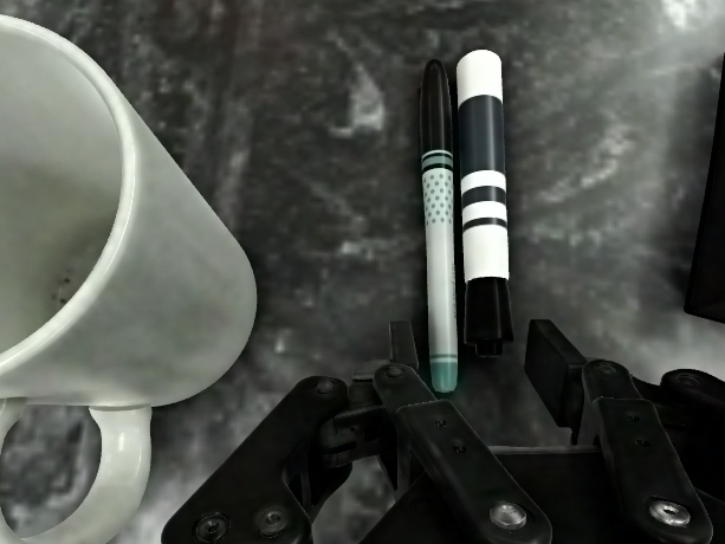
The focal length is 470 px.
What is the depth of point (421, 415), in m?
0.098
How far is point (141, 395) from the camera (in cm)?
14.4
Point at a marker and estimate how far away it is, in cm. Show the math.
Position in the image: (490, 227)
Edge pixels: (460, 167), (504, 166)
Size in the image = √((504 − 460)² + (167 − 166)²) = 44 px
Real size ≈ 1.7 cm
Depth = focal length × real size ÷ size in the image = 470 × 1.7 ÷ 44 = 18.2 cm
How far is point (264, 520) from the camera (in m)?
0.077
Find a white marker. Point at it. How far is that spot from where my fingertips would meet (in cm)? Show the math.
Where the fingertips would meet: at (467, 341), depth ≈ 17.2 cm
White marker: at (440, 343), depth ≈ 17.3 cm
Ahead = object depth − fingertip depth = 17.3 − 17.2 = 0.1 cm
Right of the fingertips ≈ -0.9 cm
Down from the fingertips ≈ 0.1 cm
Distance = √(ahead² + right² + down²) = √(0.1² + (-0.9)² + 0.1²) = 0.9 cm
